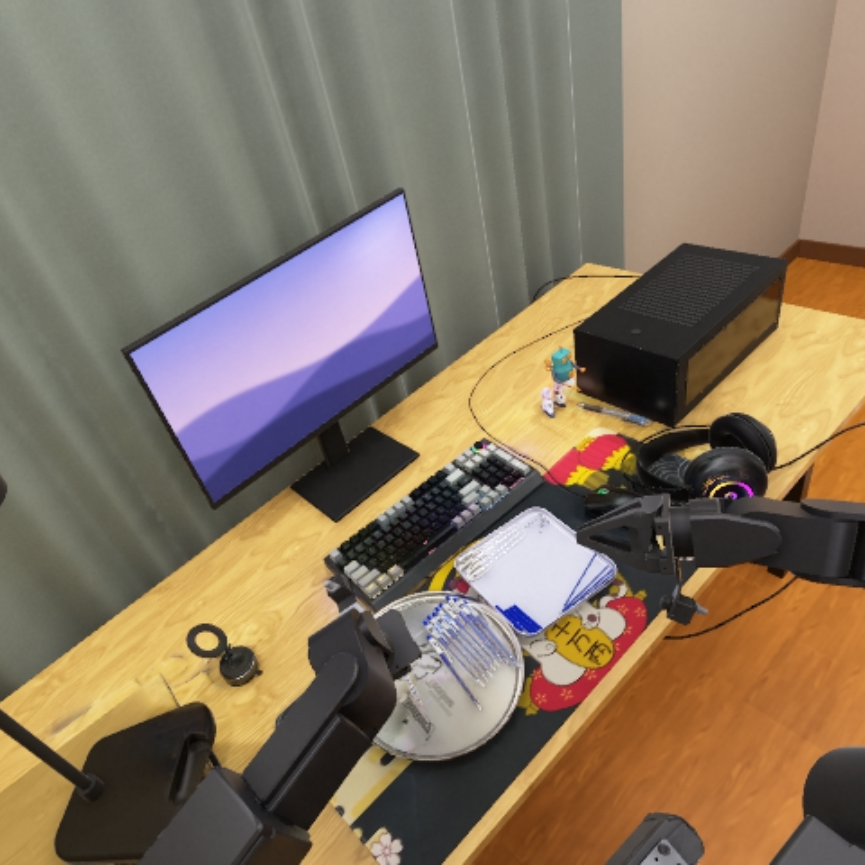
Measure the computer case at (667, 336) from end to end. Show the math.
Actual span ≈ 39.8 cm
Opposite edges: (600, 400), (755, 254)
Span in pixels = √((755 − 600)² + (400 − 254)²) = 213 px
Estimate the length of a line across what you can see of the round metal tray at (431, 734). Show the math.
Actual span ≈ 24.7 cm
Opposite edges: (448, 591), (448, 760)
Span in pixels = 760 − 591 = 169 px
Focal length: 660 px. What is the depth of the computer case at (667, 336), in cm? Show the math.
Distance from the camera = focal length × actual span ÷ span in pixels = 660 × 39.8 ÷ 213 = 123.3 cm
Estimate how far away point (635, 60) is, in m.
1.66
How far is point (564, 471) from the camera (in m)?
1.16
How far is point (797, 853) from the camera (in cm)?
46.7
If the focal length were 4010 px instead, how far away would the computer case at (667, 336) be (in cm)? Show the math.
Distance from the camera = focal length × actual span ÷ span in pixels = 4010 × 39.8 ÷ 213 = 749.3 cm
